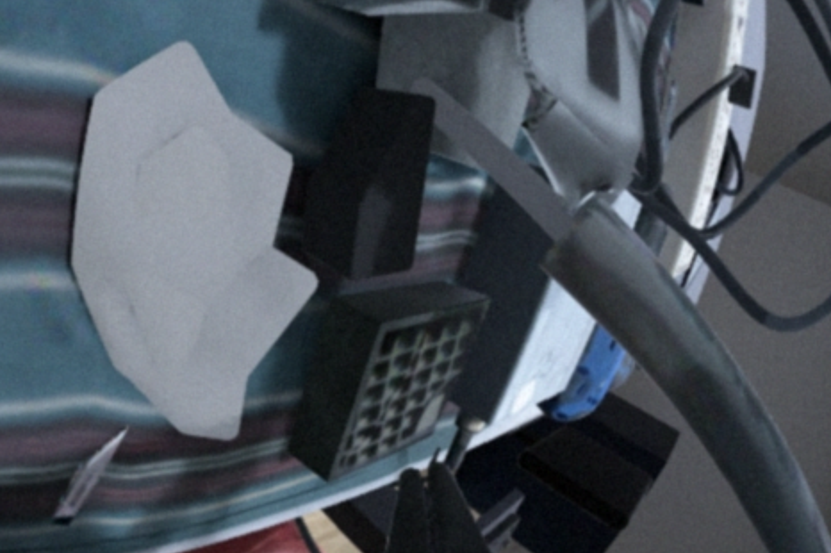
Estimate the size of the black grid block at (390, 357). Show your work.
Physical size ~ 6.6 cm
Edge pixels: (350, 472), (416, 284)
Size in pixels = sqrt((416 - 350)**2 + (472 - 284)**2) = 199 px
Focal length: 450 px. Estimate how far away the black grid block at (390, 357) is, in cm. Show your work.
Distance = focal length * physical size / size in pixels = 450 * 6.6 / 199 = 14.9 cm
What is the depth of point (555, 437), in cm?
146.9
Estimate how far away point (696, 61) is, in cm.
25.3
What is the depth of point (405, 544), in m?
0.070
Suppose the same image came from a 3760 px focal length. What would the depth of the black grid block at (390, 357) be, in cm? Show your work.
Distance = focal length * physical size / size in pixels = 3760 * 6.6 / 199 = 124.7 cm
